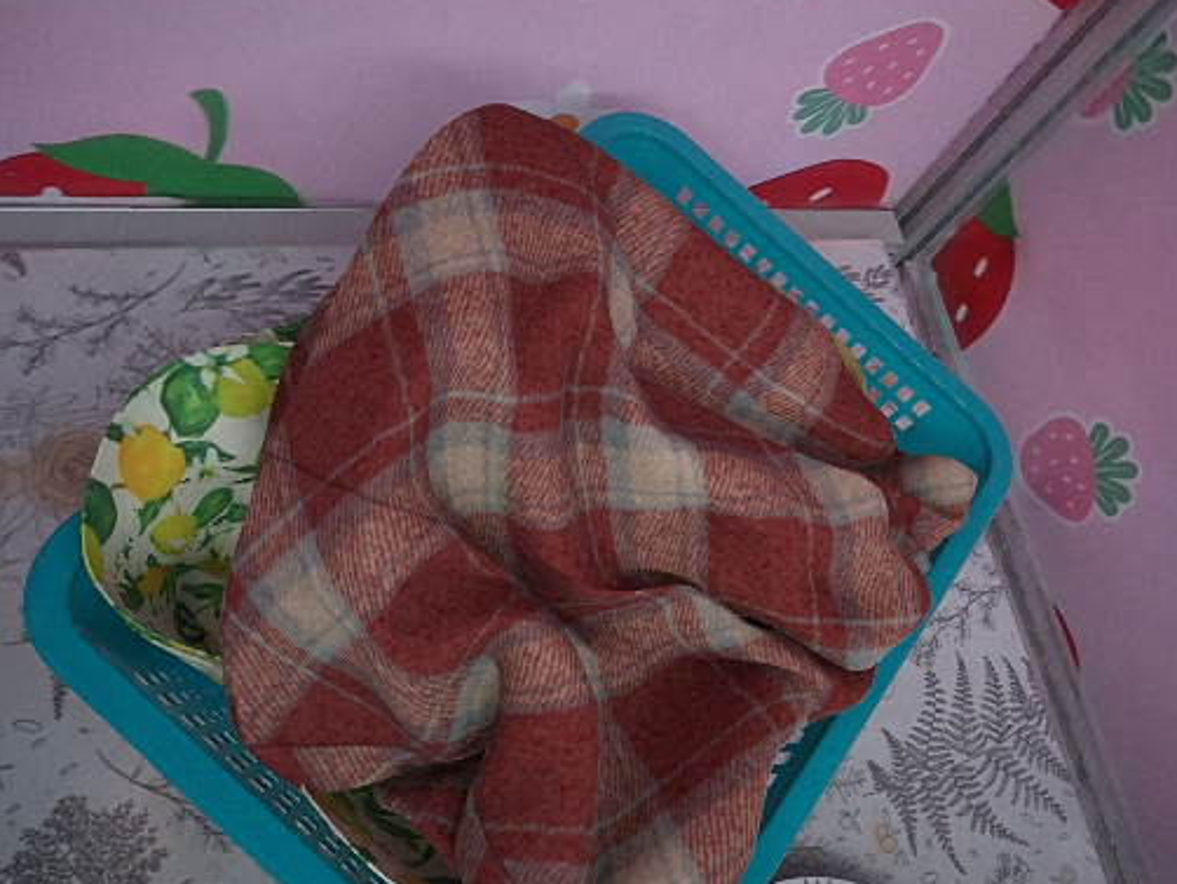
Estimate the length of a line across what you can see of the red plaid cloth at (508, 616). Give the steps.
Actual span: about 25.1 cm
Edge pixels: (377, 804), (752, 270)
Span in pixels = sqrt((752 - 377)^2 + (804 - 270)^2) = 653 px
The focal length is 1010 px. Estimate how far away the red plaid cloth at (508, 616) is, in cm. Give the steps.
Distance from the camera = focal length * actual span / span in pixels = 1010 * 25.1 / 653 = 38.8 cm
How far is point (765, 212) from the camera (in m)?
0.495
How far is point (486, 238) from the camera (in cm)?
34.1
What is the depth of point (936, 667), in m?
0.549
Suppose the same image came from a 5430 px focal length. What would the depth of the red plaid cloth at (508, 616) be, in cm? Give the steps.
Distance from the camera = focal length * actual span / span in pixels = 5430 * 25.1 / 653 = 208.7 cm
